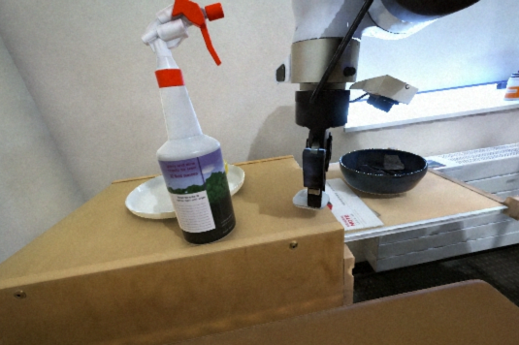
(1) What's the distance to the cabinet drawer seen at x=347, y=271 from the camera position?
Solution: 36.7 cm.
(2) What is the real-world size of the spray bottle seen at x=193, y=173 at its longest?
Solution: 22.4 cm.
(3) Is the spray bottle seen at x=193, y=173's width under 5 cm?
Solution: No.
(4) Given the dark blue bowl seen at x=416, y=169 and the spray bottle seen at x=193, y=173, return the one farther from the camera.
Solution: The dark blue bowl.
